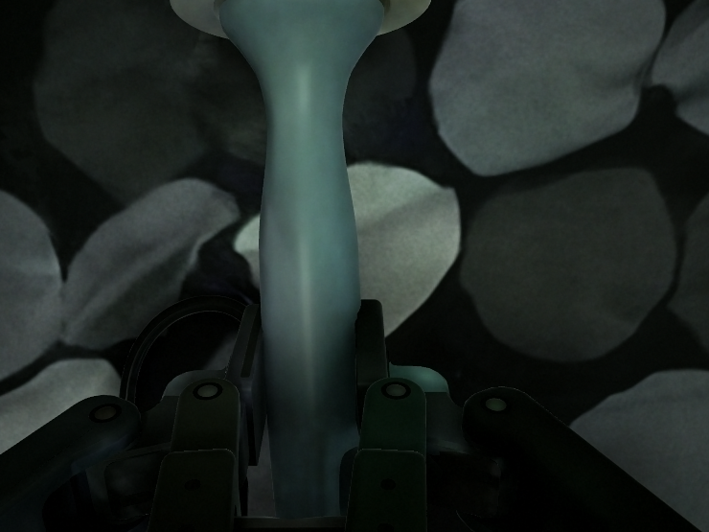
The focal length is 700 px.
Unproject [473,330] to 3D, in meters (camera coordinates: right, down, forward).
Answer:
(0.046, 0.025, 0.269)

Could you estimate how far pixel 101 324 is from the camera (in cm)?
26.8

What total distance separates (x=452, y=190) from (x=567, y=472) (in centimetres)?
15.6

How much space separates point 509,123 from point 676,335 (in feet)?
0.35

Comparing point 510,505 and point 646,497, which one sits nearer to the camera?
point 646,497

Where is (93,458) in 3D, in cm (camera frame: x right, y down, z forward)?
(-4.6, 3.4, 12.4)

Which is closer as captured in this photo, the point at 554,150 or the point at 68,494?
the point at 68,494

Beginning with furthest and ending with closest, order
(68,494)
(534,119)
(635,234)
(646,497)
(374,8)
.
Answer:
(635,234), (534,119), (374,8), (68,494), (646,497)

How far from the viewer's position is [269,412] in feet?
0.54

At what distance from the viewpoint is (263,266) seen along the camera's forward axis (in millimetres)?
161

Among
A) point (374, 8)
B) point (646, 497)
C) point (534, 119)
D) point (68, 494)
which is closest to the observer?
point (646, 497)

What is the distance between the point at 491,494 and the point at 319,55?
0.10m

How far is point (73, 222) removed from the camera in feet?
0.89

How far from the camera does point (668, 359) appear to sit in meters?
0.26

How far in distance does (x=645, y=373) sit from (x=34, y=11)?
0.26m

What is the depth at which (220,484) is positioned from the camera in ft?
0.35

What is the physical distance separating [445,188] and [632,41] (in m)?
0.08

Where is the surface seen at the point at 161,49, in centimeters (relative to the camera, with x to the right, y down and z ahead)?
(-7.3, -8.2, 26.4)

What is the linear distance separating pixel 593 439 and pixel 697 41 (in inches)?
5.98

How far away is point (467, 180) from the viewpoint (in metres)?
0.26

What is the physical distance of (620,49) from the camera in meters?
0.24

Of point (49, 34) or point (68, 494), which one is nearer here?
point (68, 494)

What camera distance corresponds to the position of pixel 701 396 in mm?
262
